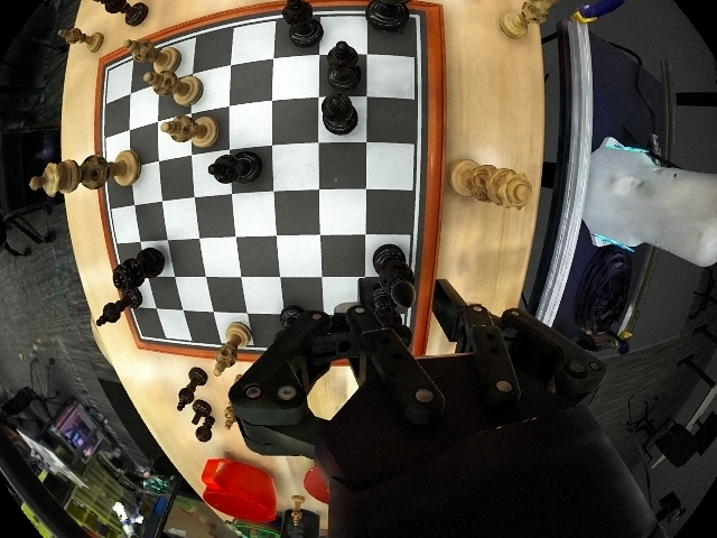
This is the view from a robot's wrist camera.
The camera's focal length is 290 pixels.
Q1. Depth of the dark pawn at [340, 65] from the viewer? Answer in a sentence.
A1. I'd say 16 cm.

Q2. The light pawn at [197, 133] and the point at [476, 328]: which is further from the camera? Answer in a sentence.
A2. The light pawn at [197, 133] is farther.

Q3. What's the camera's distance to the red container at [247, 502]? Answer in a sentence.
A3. I'd say 41 cm.

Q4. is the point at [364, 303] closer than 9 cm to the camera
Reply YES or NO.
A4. NO

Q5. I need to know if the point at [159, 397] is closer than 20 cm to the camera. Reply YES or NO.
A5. NO

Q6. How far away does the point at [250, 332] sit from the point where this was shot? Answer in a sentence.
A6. It's about 28 cm away.

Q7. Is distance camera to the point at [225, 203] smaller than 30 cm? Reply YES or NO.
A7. YES

